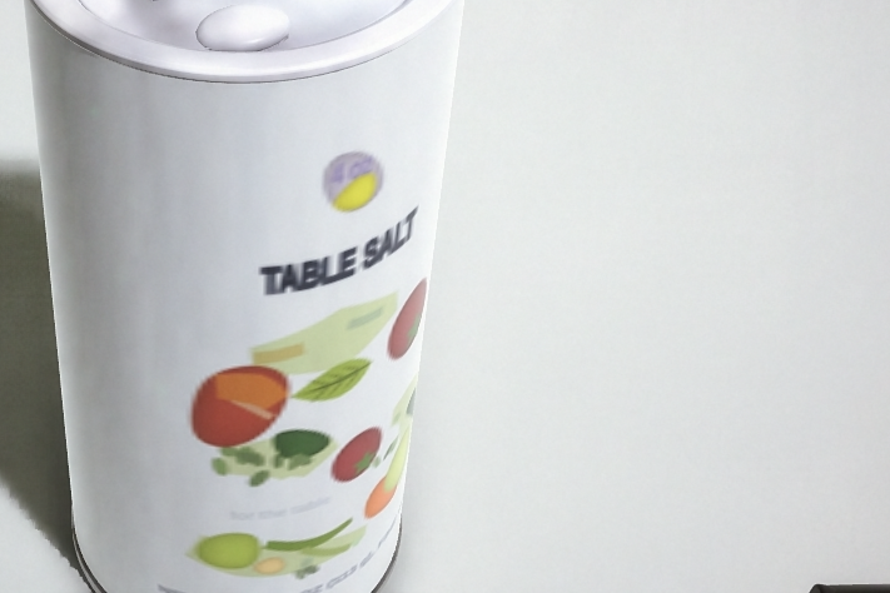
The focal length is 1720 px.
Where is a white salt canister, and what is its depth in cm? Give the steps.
Pixel: (242, 315)
Edges: (44, 208), (439, 208)
Span in pixels = 439 − 44 = 395 px
Real span ≈ 3.9 cm
Depth = focal length × real span ÷ span in pixels = 1720 × 3.9 ÷ 395 = 17.0 cm
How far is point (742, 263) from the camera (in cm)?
25.2
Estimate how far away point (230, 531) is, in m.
0.19
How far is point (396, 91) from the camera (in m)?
0.15
